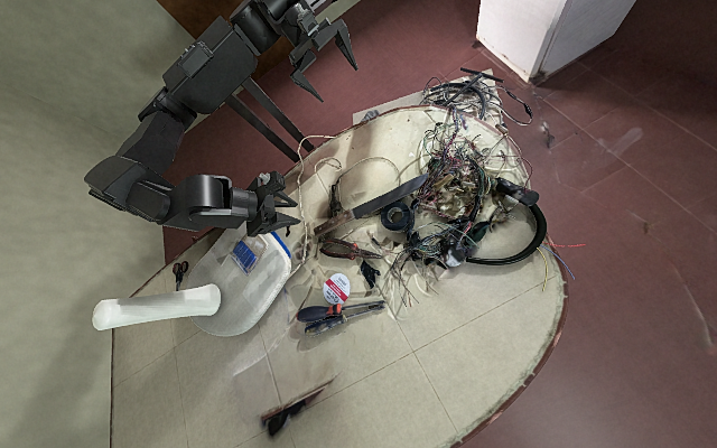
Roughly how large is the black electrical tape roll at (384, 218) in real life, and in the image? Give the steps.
Physical size ~ 7.9 cm
Opposite edges: (380, 216), (413, 216)
Apparent size = 413 - 380 = 33 px
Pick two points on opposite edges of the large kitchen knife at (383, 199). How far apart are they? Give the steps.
Physical size ~ 30.5 cm
Opposite edges: (314, 232), (426, 179)
Apparent size = sqrt((426 - 314)**2 + (232 - 179)**2) = 124 px
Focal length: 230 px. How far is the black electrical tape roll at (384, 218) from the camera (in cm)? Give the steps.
Depth = focal length * physical size / apparent size = 230 * 7.9 / 33 = 55.1 cm
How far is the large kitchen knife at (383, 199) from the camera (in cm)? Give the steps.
Depth = focal length * physical size / apparent size = 230 * 30.5 / 124 = 56.6 cm
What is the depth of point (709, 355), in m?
1.048
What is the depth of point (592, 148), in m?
1.413
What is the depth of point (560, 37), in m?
1.301
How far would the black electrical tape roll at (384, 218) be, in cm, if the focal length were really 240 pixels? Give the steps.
Depth = focal length * physical size / apparent size = 240 * 7.9 / 33 = 57.5 cm
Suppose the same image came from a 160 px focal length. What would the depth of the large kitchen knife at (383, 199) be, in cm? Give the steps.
Depth = focal length * physical size / apparent size = 160 * 30.5 / 124 = 39.4 cm
